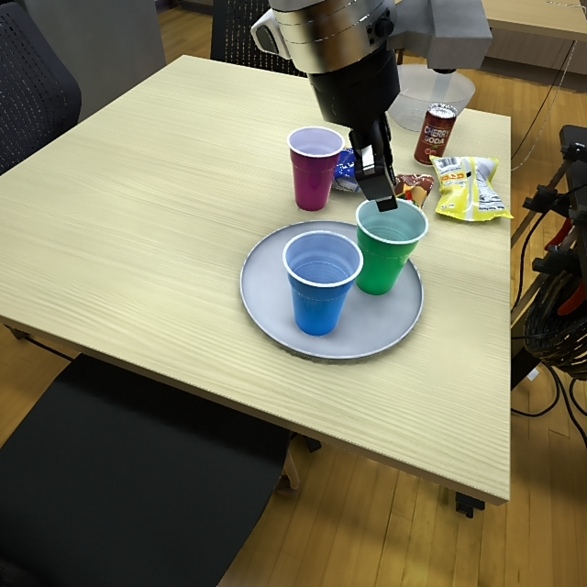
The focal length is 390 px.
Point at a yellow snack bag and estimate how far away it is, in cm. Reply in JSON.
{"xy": [460, 189], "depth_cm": 69.4}
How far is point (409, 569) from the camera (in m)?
0.95
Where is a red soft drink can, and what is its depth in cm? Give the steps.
Pixel: (435, 120)
Opposite edges: (420, 130), (448, 139)
Apparent size = √((448 - 420)² + (139 - 130)²) = 29 px
Physical size ≈ 5.5 cm
Distance = focal length × physical size / apparent size = 390 × 5.5 / 29 = 74.0 cm
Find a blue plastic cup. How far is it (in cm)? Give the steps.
Pixel: (309, 257)
Opposite edges: (295, 321), (334, 232)
Apparent size = √((334 - 295)² + (321 - 232)²) = 97 px
Physical size ≈ 12.6 cm
Distance = focal length × physical size / apparent size = 390 × 12.6 / 97 = 50.7 cm
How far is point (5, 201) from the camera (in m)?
0.68
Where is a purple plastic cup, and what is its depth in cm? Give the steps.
Pixel: (315, 180)
Opposite edges: (315, 126), (315, 210)
Apparent size = 210 - 126 = 84 px
Physical size ≈ 13.7 cm
Distance = focal length × physical size / apparent size = 390 × 13.7 / 84 = 63.6 cm
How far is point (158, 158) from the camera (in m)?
0.79
